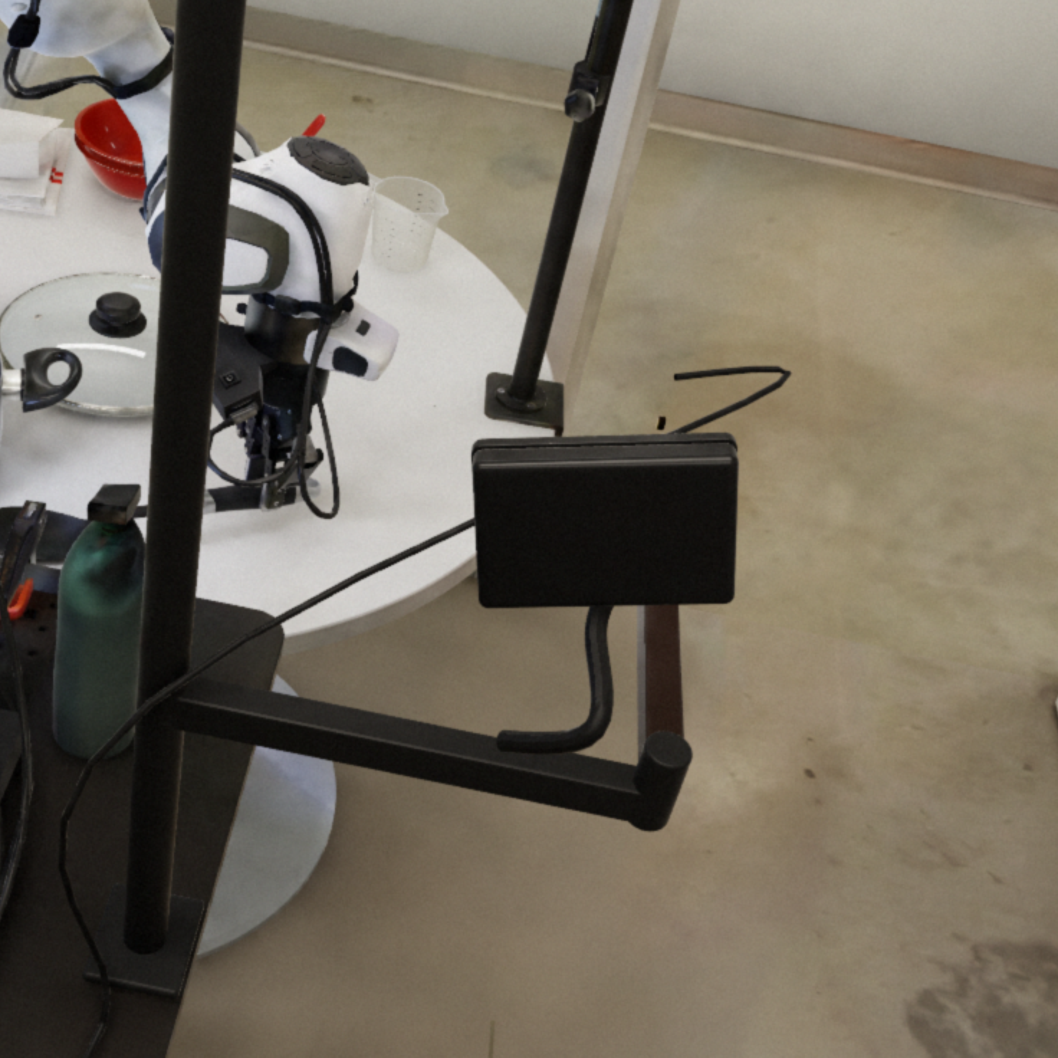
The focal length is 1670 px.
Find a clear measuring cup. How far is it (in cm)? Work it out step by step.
Position in the image: (397, 235)
Edges: (407, 177), (411, 271)
Apparent size = √((411 − 407)² + (271 − 177)²) = 94 px
Physical size ≈ 11.1 cm
Distance = focal length × physical size / apparent size = 1670 × 11.1 / 94 = 197.2 cm
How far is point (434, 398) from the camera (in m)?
1.768
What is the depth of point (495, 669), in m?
2.503
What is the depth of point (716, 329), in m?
3.317
